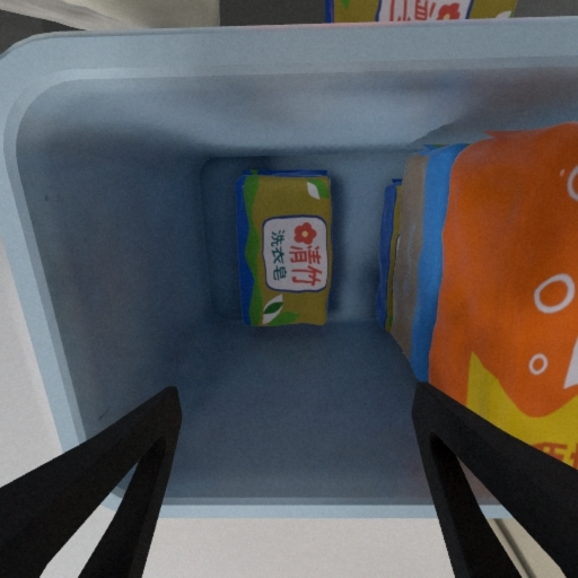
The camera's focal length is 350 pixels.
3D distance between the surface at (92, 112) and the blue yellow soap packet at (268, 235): 13.1 cm
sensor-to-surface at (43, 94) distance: 10.1 cm
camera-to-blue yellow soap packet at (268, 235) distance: 23.9 cm
